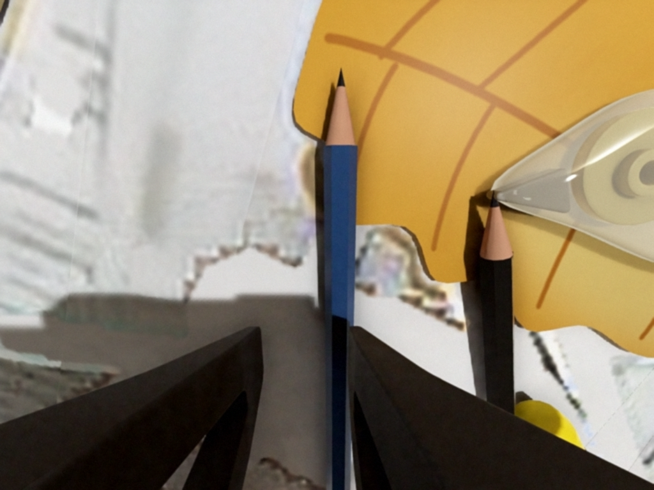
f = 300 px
what depth is the short black pencil @ <502, 311> at
Answer in cm. approximately 7.3 cm
the depth at the point at <292, 184>? Answer in cm. approximately 7.7 cm
How far is the blue pencil @ <336, 395> from me, looking through this camera? Answer in cm. approximately 8.2 cm
